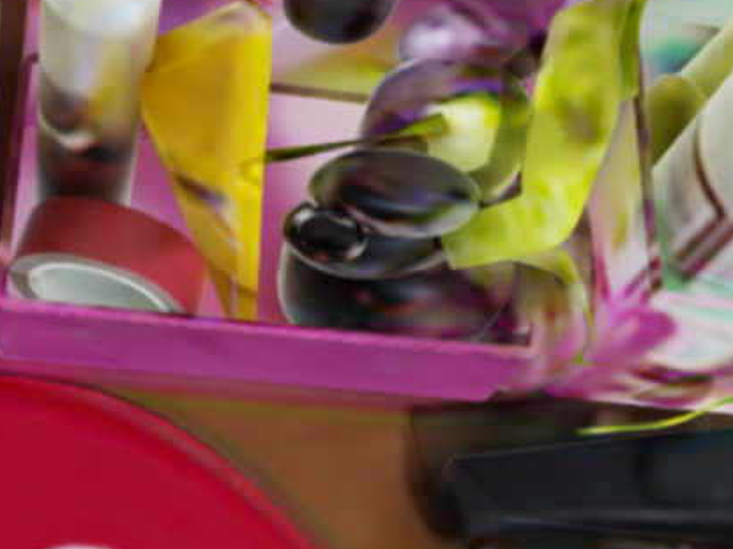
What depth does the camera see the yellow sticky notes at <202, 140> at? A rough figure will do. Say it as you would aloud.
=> Twenty-seven centimetres.
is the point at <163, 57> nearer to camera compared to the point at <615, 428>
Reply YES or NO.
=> YES.
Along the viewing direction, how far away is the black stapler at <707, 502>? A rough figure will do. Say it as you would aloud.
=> Thirty-one centimetres.
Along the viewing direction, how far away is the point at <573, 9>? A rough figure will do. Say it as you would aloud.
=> Twenty-nine centimetres.
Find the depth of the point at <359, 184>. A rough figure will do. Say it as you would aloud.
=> Twenty-five centimetres.
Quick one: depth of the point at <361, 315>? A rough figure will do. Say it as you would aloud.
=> Twenty-nine centimetres.
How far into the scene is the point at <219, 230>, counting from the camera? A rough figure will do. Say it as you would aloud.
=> Twenty-nine centimetres.
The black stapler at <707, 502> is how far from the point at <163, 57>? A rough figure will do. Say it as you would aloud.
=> Fifteen centimetres.
